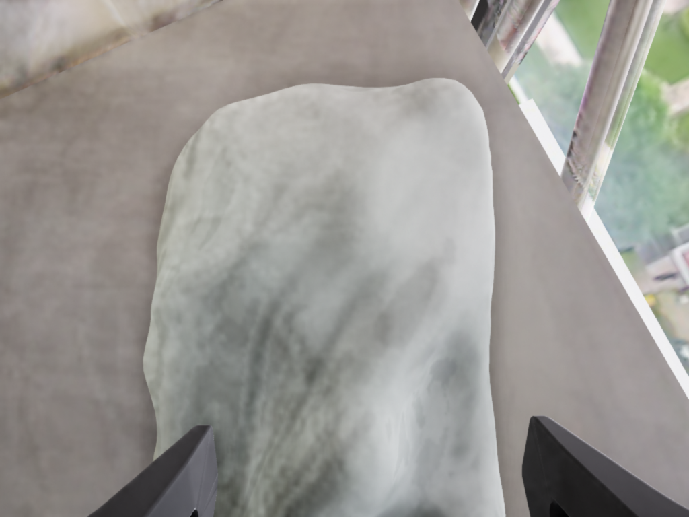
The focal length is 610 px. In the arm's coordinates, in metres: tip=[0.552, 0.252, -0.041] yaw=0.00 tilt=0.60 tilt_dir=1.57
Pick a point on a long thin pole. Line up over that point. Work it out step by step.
Long thin pole: at (629, 57)
Spot straight below the gripper: (368, 443)
Gap right in the picture ≈ 0.140 m
Gap up in the picture ≈ 0.165 m
Picture right, in the arm's axes = (cos(yaw), sin(yaw)) = (cos(0.00), sin(0.00)) = (1.000, 0.000)
Picture up, in the arm's axes = (-sin(yaw), cos(yaw)) = (0.000, 1.000)
Move = gap right × picture right + gap up × picture up = 0.140 × (1.000, 0.000) + 0.165 × (0.000, 1.000) = (0.140, 0.165) m
New position = tip + move = (0.552, 0.252) + (0.140, 0.165) = (0.692, 0.417) m
Distance to move = √(0.140² + 0.165²) = 0.216 m
Already lined up (within 0.02 m)? 0.216 ≥ 0.02, so no
